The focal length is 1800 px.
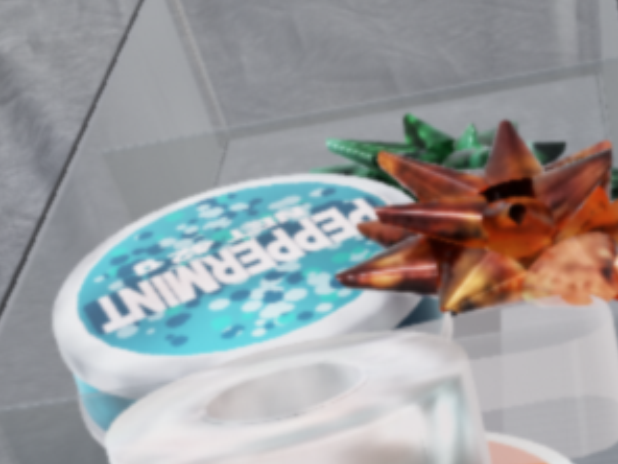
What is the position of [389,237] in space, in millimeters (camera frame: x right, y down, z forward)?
(15, 1, 330)

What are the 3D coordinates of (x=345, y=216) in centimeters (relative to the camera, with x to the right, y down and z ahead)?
(0.7, -0.3, 36.8)

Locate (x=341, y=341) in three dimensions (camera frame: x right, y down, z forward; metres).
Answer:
(0.006, 0.019, 0.307)

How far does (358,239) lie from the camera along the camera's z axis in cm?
35.8

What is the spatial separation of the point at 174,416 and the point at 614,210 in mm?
96

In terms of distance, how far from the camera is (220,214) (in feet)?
1.254

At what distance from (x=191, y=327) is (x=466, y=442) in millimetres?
84

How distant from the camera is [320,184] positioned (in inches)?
15.11

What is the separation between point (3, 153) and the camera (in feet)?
1.934

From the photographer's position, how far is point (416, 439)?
0.263 m

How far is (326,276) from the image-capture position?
34.7 cm

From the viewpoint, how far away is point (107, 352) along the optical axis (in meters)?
0.342

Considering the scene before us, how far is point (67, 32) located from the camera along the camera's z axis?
2.199 ft

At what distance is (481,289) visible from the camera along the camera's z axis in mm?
306
